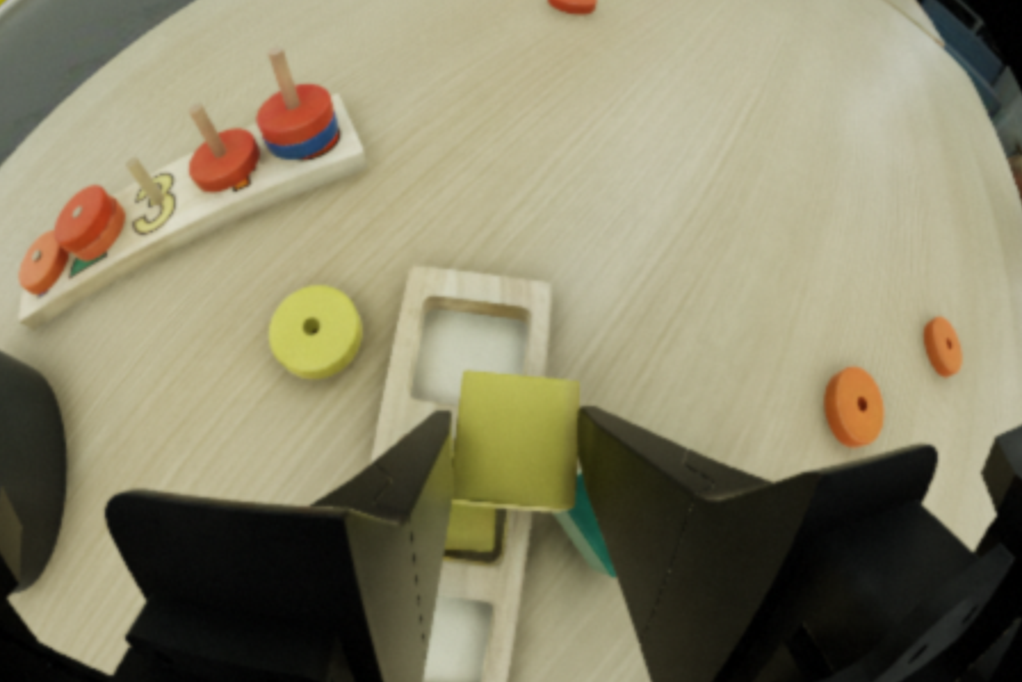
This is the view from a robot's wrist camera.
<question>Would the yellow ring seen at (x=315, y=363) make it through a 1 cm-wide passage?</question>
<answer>No</answer>
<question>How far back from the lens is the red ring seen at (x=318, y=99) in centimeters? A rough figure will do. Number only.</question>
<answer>18</answer>
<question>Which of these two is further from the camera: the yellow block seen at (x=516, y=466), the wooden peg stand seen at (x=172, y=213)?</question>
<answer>wooden peg stand</answer>
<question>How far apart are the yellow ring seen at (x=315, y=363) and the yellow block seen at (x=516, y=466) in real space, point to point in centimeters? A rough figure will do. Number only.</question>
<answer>9</answer>
